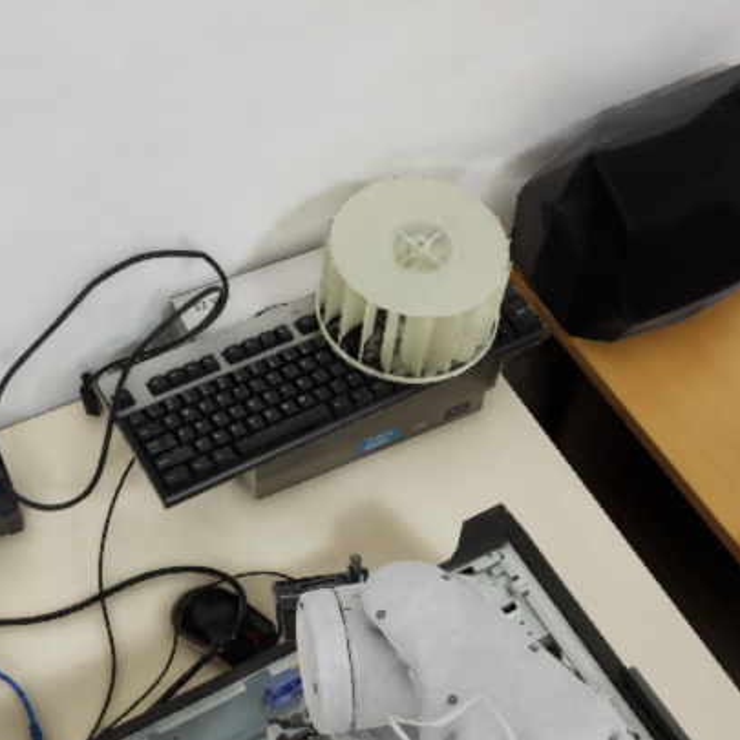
Depth estimate for the point at 711,645, please.
169 cm

Please determine how far apart the point at 711,645 and the point at 55,15 are.
117 cm

Report the depth value at the black backpack near 711,223.
138 cm

Which is the more distant of the point at 718,353 and the cream fan wheel near 379,232?
the point at 718,353

What distance is the point at 13,311 from the camera at?
127 cm

How far back from the lens is the point at 101,512?
134 cm

